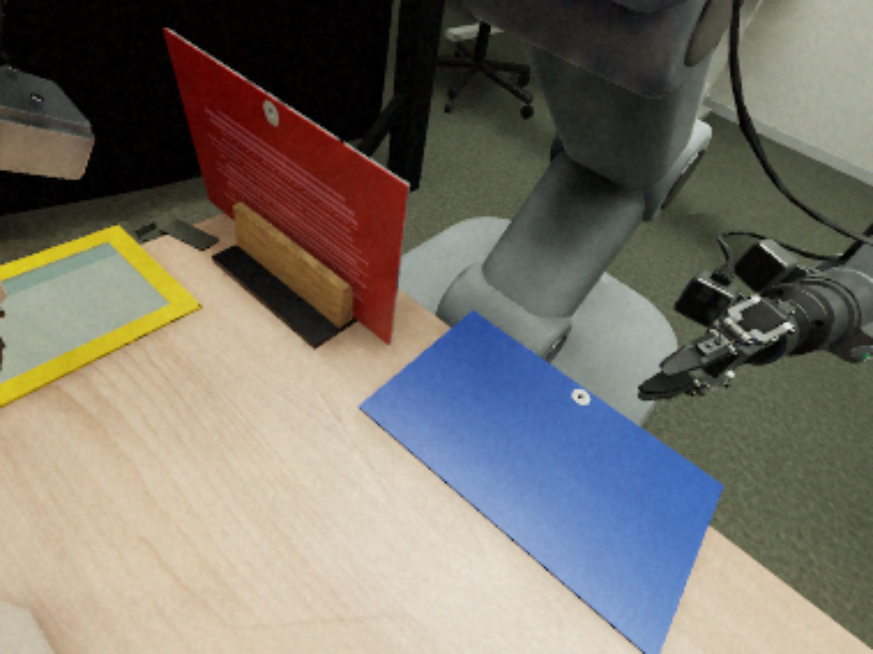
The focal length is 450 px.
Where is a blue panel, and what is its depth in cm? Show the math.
Position in the image: (639, 500)
Opposite edges: (426, 348), (689, 575)
Apparent span = sqrt((689 - 426)^2 + (575 - 348)^2) = 347 px
Actual span: about 23.7 cm
Distance from the camera = focal length * actual span / apparent span = 450 * 23.7 / 347 = 30.7 cm
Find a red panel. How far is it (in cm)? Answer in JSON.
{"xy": [272, 141], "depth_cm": 30.4}
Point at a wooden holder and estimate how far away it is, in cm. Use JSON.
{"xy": [323, 295], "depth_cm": 34.8}
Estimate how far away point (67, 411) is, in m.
0.287
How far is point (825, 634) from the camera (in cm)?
28.1
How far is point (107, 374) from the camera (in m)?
0.308
